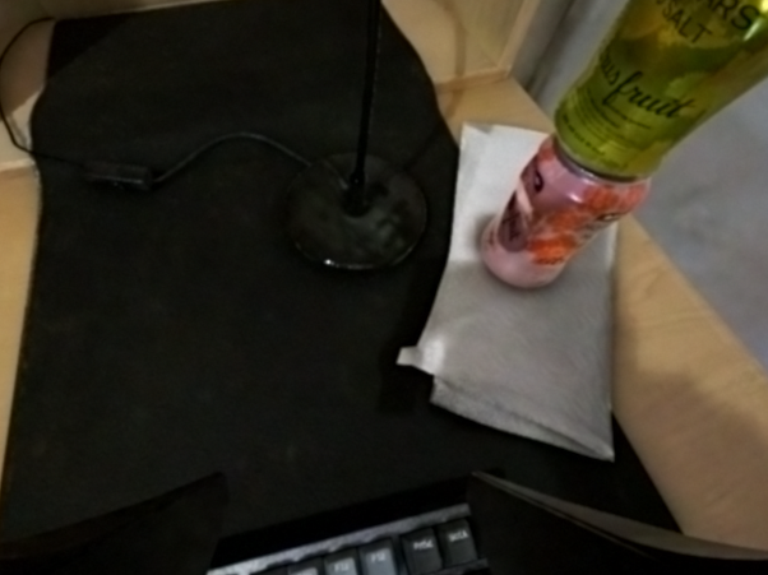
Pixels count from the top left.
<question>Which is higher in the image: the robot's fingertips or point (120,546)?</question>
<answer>the robot's fingertips</answer>
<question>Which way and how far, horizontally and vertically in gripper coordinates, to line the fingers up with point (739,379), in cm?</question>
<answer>right 29.4 centimetres, down 7.6 centimetres</answer>
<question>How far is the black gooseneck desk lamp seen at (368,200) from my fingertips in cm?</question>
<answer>around 24.3 centimetres</answer>
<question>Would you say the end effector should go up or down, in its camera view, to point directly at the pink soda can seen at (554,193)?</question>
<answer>up</answer>
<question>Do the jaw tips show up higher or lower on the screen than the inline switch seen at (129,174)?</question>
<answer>lower</answer>
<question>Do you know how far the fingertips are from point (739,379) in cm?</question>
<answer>around 33.6 centimetres</answer>
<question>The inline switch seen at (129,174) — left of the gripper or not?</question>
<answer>yes</answer>
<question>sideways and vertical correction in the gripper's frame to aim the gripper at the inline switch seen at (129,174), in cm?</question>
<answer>left 18.7 centimetres, up 5.6 centimetres</answer>
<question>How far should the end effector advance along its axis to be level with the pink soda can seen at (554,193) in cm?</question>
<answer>around 13.8 centimetres</answer>
